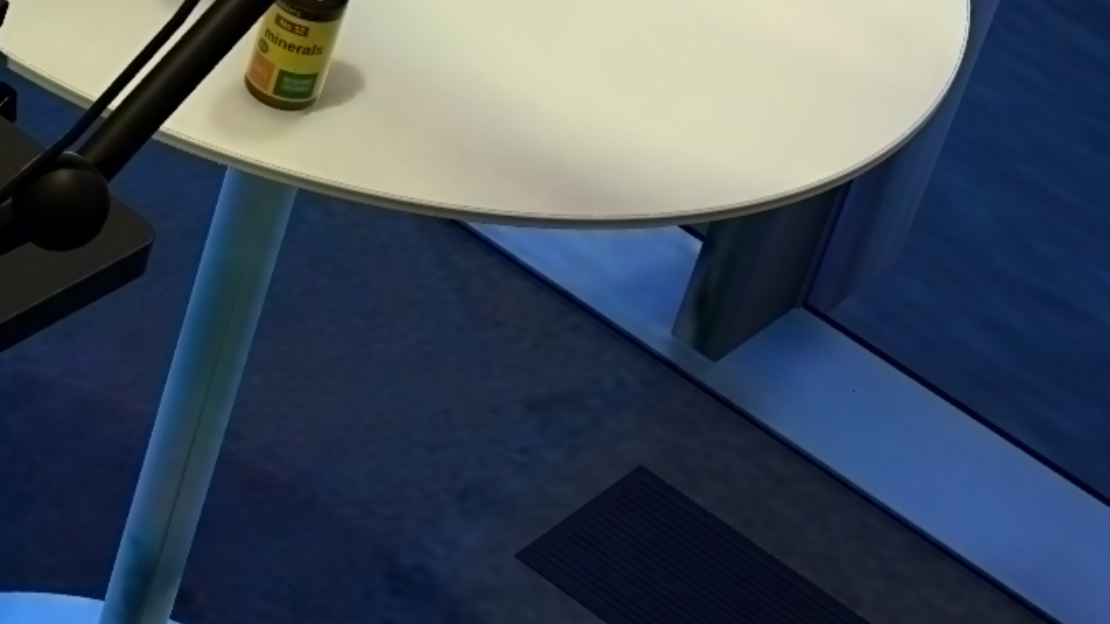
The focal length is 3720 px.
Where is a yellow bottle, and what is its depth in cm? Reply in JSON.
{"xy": [308, 40], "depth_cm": 231.3}
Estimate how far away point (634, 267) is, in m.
4.118
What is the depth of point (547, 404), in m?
3.902
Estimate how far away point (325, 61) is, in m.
2.332
